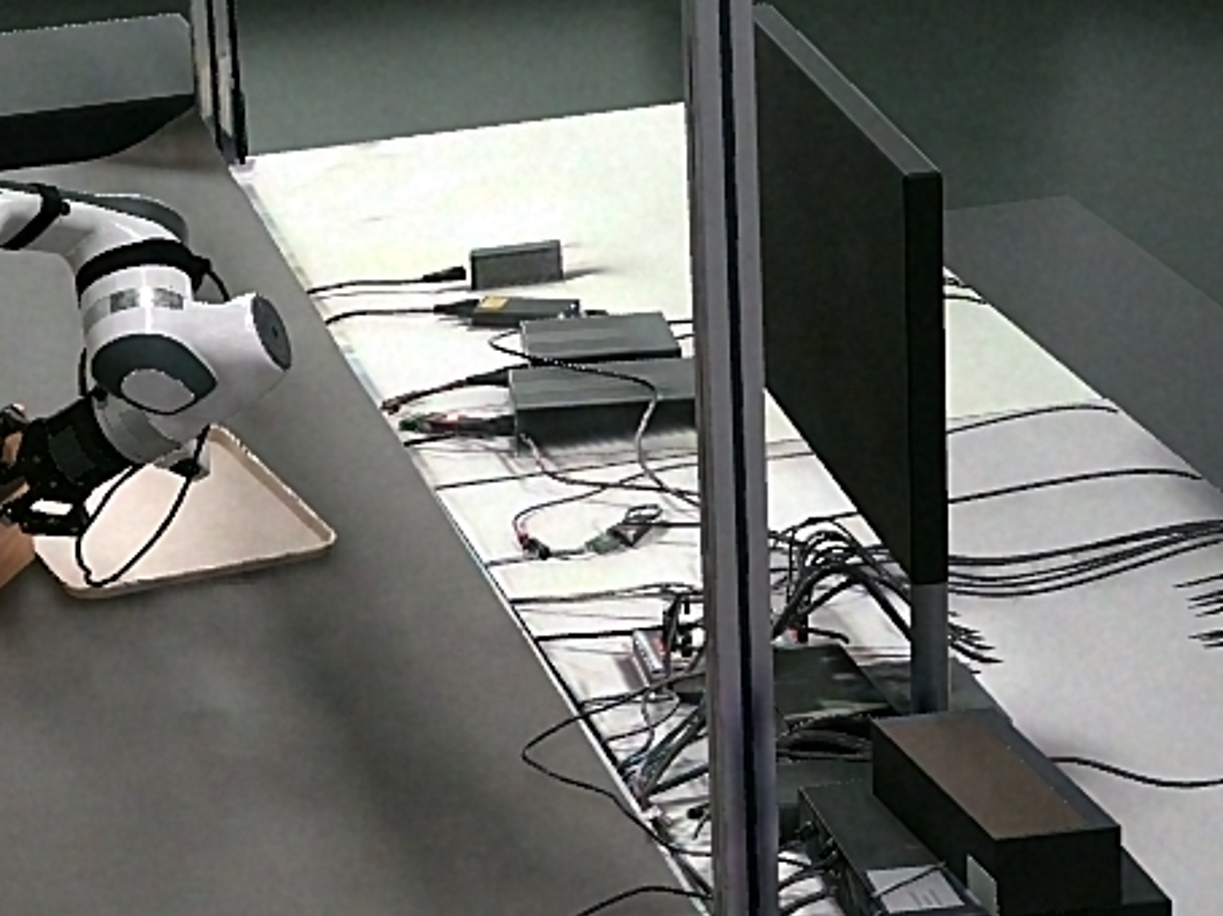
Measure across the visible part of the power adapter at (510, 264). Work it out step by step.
Physical span: about 10.2 cm
Opposite edges: (471, 269), (562, 259)
Span in pixels = sqrt((562 - 471)^2 + (269 - 259)^2) = 92 px
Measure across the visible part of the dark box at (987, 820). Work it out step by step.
Physical span: about 11.4 cm
Opposite edges: (945, 861), (1050, 761)
Span in pixels = sqrt((1050 - 945)^2 + (861 - 761)^2) = 145 px
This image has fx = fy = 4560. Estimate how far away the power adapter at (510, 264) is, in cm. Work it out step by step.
Distance = focal length * physical span / span in pixels = 4560 * 10.2 / 92 = 505.6 cm
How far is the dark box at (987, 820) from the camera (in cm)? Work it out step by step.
Distance = focal length * physical span / span in pixels = 4560 * 11.4 / 145 = 358.5 cm
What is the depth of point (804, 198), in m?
3.72
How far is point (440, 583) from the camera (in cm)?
415.3
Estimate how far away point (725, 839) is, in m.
3.28
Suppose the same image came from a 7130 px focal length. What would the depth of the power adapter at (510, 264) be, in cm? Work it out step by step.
Distance = focal length * physical span / span in pixels = 7130 * 10.2 / 92 = 790.5 cm
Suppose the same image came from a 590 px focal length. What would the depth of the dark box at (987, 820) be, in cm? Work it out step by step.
Distance = focal length * physical span / span in pixels = 590 * 11.4 / 145 = 46.4 cm
